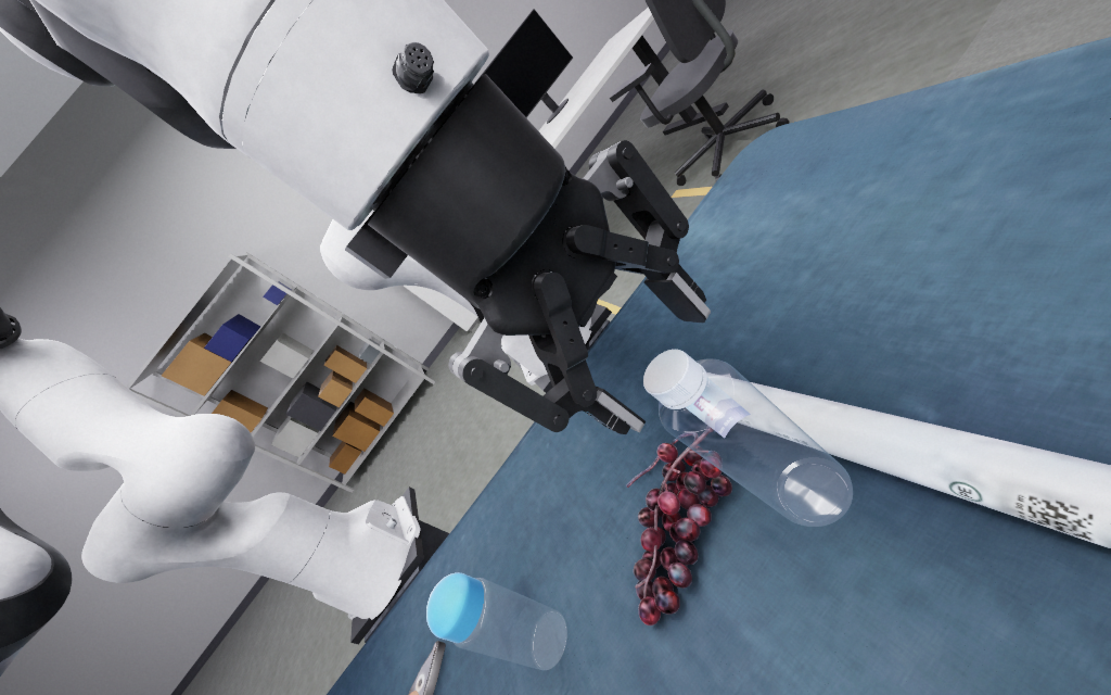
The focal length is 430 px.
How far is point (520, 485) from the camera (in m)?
0.607
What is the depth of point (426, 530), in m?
0.797
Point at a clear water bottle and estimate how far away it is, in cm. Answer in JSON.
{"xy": [751, 458], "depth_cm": 25.6}
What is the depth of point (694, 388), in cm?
24.0
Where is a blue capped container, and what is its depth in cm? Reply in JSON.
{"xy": [505, 626], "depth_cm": 36.7}
